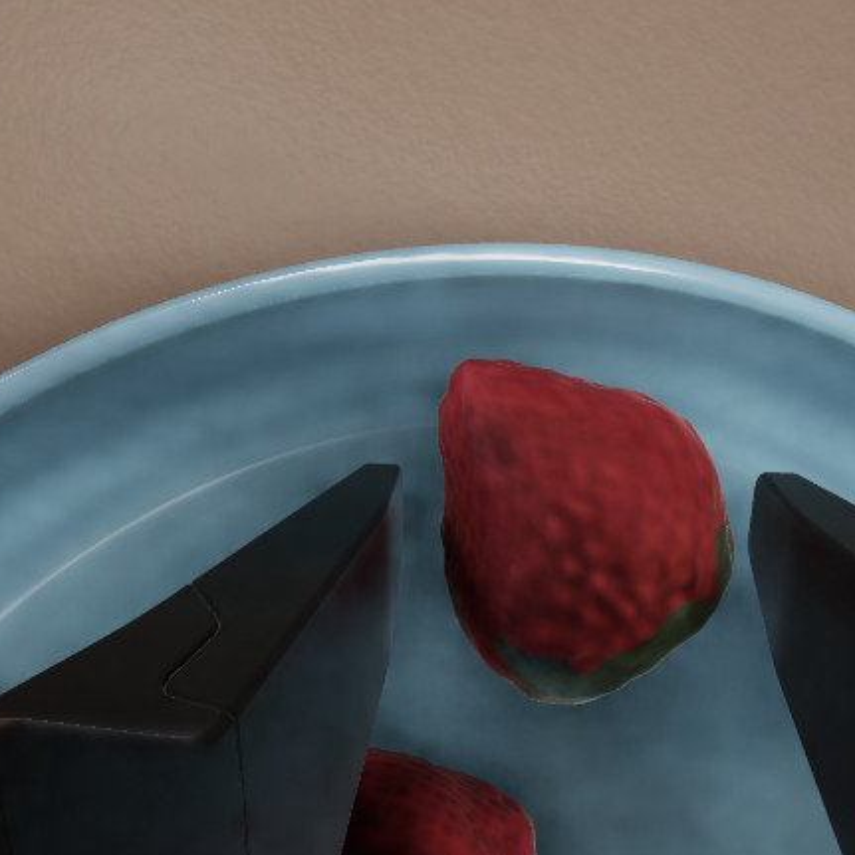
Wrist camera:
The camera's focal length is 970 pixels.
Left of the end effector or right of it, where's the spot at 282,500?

left

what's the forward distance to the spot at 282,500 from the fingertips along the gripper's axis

about 0.9 centimetres

